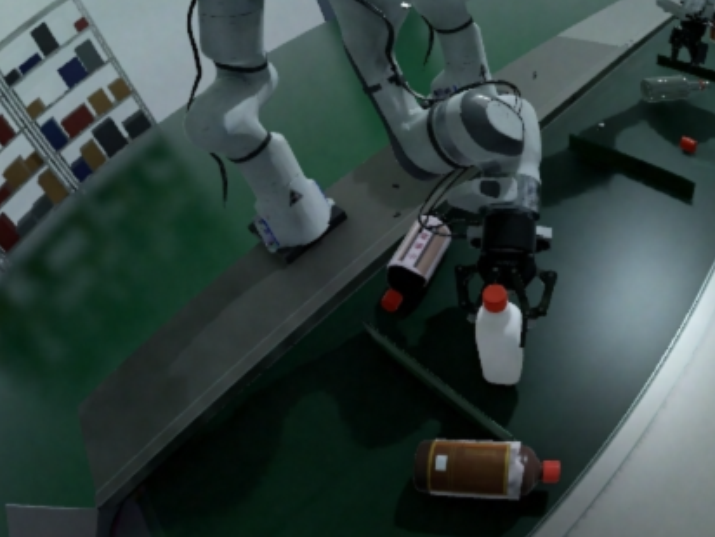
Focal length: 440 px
**Question:** Using depth, how far is the brown bottle at <479, 464> from the green belt cleat at <380, 339>, in inches? Don't use digits.
**Answer:** eleven inches

**Question:** Is the black bottle at <415, 247> more in the foreground than the clear bottle at <648, 89>? Reply YES or NO.
**Answer:** YES

**Question:** Distance to the green belt cleat at <380, 339> exceeds distance to the brown bottle at <479, 464> by how much, in inches? Don't use digits.
**Answer:** ten inches

**Question:** Measure the straight-line distance from the black bottle at <415, 247> to the clear bottle at <648, 89>. I need it in inches. Don't use digits.
**Answer:** thirty-three inches

**Question:** Need to know the nearer one: the white bottle at <497, 358> or pixel <278, 258>.
**Answer:** the white bottle at <497, 358>

**Question:** what is distance of pixel <592, 33> to the camera
I need it in inches. Don't use digits.
**Answer:** fifty-three inches

**Question:** Can you tell if pixel <518, 207> is more than 40 inches away from the camera? Reply YES or NO.
**Answer:** NO

**Question:** Please tell me the depth of pixel <108, 438> as seen from the camera. I need it in inches. Don't use digits.
**Answer:** thirty inches

